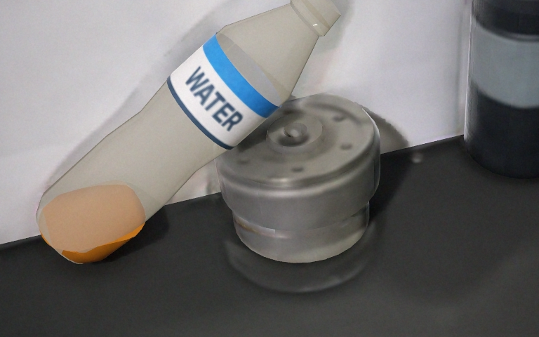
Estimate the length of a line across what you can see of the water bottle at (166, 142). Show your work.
Real span ≈ 22.6 cm
Edges: (52, 247), (311, 12)
Apparent span = sqrt((311 - 52)^2 + (247 - 12)^2) = 350 px
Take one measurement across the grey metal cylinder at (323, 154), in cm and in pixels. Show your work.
Real span ≈ 11.2 cm
Edges: (244, 219), (370, 116)
Apparent span = sqrt((370 - 244)^2 + (219 - 116)^2) = 163 px
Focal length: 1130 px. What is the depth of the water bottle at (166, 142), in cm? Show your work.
Depth = focal length * real span / apparent span = 1130 * 22.6 / 350 = 73.0 cm
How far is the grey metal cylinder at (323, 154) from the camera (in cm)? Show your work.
Depth = focal length * real span / apparent span = 1130 * 11.2 / 163 = 77.6 cm
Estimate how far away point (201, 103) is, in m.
0.70
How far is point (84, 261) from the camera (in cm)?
75.0
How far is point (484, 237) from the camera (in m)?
0.77
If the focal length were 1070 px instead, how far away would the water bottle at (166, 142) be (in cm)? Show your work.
Depth = focal length * real span / apparent span = 1070 * 22.6 / 350 = 69.1 cm
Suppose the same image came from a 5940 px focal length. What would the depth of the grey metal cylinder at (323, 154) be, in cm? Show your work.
Depth = focal length * real span / apparent span = 5940 * 11.2 / 163 = 408.1 cm
